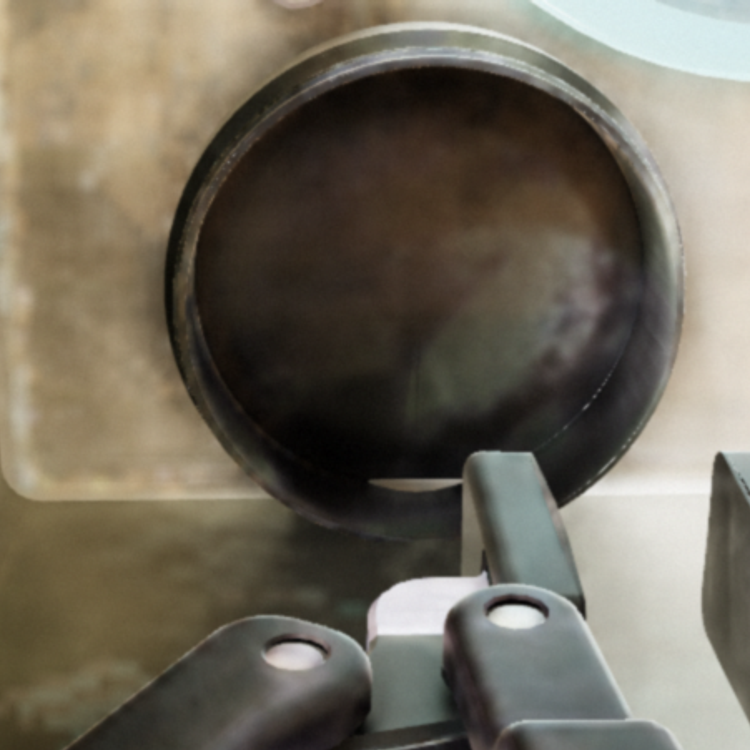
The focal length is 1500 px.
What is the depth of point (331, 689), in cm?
11.4
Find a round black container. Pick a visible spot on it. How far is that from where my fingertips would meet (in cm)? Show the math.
Where the fingertips would meet: at (619, 532), depth ≈ 17.0 cm
Round black container: at (403, 167), depth ≈ 28.2 cm
Ahead = object depth - fingertip depth = 28.2 - 17.0 = 11.2 cm
Right of the fingertips ≈ -1.5 cm
Down from the fingertips ≈ -5.8 cm
Total distance = √(ahead² + right² + down²) = √(11.2² + (-1.5)² + (-5.8)²) = 12.7 cm
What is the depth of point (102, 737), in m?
0.107
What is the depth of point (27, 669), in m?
0.238
